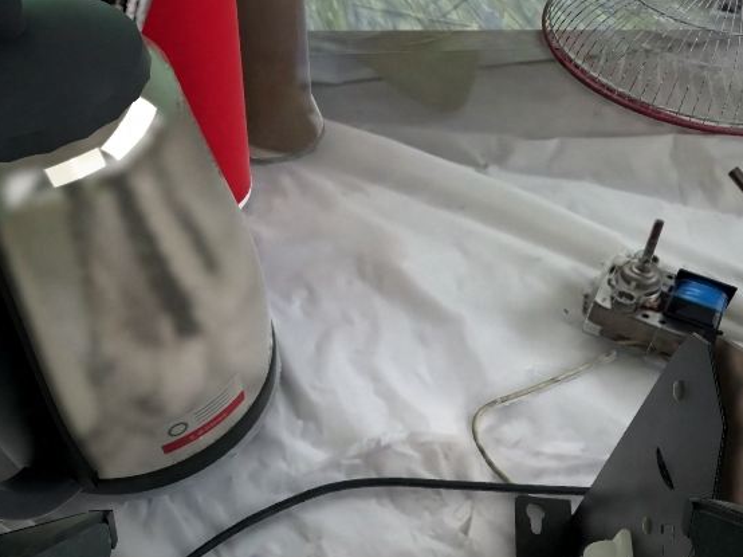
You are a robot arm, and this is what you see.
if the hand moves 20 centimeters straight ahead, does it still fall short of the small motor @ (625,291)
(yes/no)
yes
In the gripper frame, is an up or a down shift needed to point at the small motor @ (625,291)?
down
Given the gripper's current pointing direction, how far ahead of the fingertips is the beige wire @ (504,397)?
31.8 centimeters
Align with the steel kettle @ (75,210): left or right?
left
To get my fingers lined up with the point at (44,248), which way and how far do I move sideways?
12.8 centimeters to the left
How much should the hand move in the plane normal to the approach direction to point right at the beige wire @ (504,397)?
8.7 centimeters to the right and 12.7 centimeters down
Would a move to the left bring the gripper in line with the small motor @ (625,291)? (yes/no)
no
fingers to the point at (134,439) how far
29.2 centimeters
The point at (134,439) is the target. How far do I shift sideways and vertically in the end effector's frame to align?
11.8 centimeters to the left and 11.4 centimeters down
